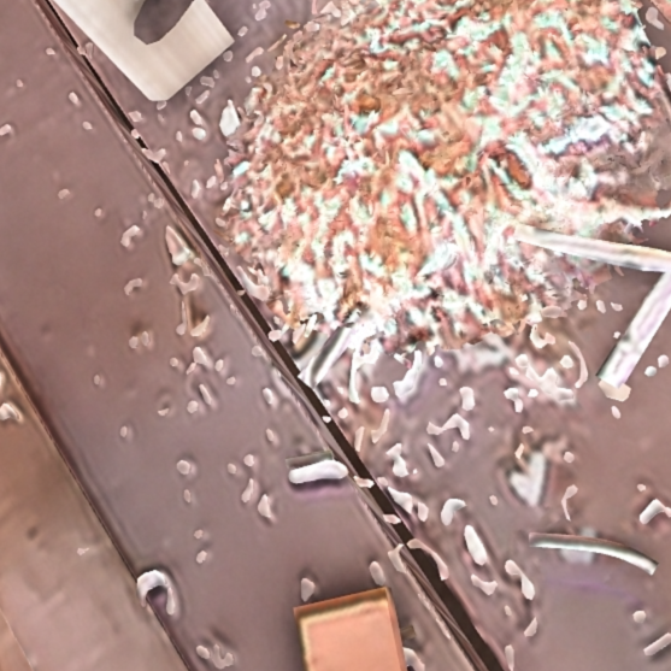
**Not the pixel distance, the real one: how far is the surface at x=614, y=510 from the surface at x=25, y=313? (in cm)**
Around 25.2cm, point to point.

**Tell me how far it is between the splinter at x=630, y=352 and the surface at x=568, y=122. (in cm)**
9.0cm or so.

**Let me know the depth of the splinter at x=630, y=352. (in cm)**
Roughly 59.8cm.

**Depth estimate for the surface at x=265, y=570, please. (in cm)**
Depth: 62.0cm.

